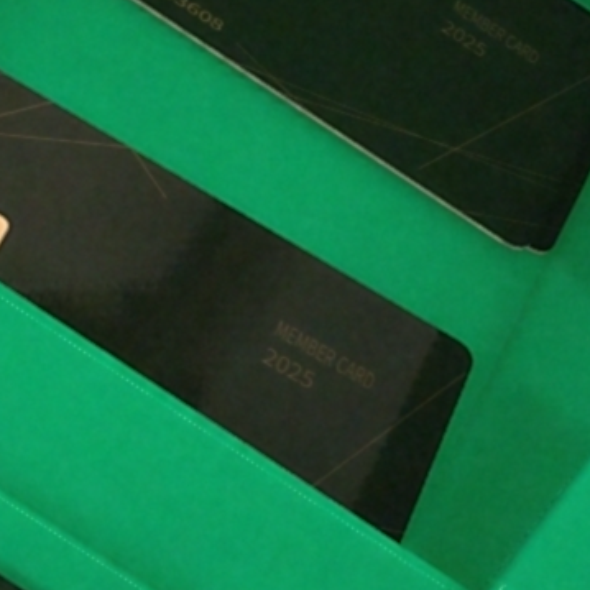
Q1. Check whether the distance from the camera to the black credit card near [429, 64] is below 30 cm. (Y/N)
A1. N

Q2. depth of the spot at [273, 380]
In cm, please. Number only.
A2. 35.5

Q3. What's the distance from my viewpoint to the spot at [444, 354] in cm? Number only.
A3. 37.0

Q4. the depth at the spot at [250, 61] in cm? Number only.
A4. 38.4

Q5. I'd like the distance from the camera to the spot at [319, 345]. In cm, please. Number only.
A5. 36.2

